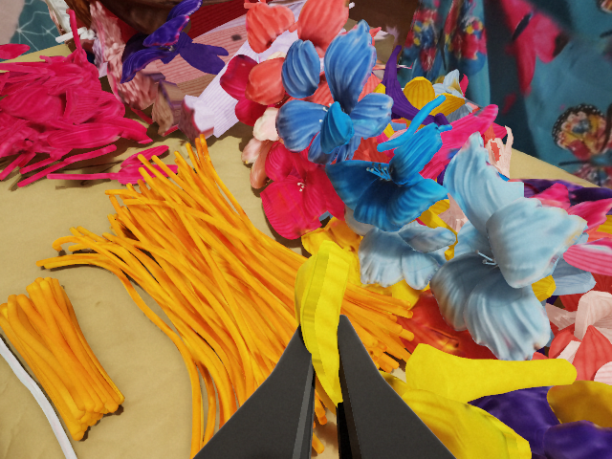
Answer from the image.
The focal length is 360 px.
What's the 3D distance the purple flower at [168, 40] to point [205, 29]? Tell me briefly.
Around 15 cm.
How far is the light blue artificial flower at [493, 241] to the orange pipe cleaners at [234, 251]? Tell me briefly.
I get 21 cm.
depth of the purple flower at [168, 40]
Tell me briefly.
The camera is 35 cm from the purple flower at [168, 40].
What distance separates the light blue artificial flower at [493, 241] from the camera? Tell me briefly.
The camera is 20 cm from the light blue artificial flower at [493, 241].
